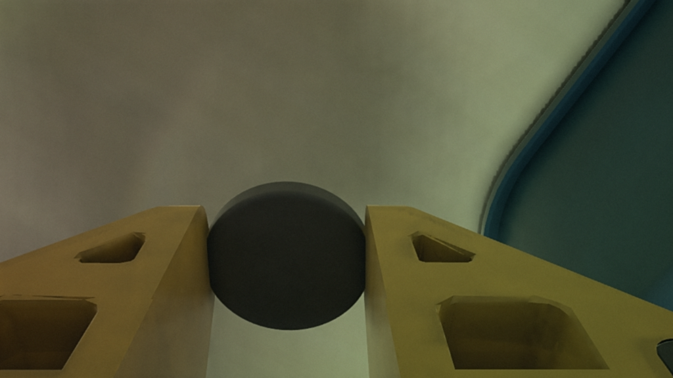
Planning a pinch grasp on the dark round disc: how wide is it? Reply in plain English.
It measures about 0.7 inches.

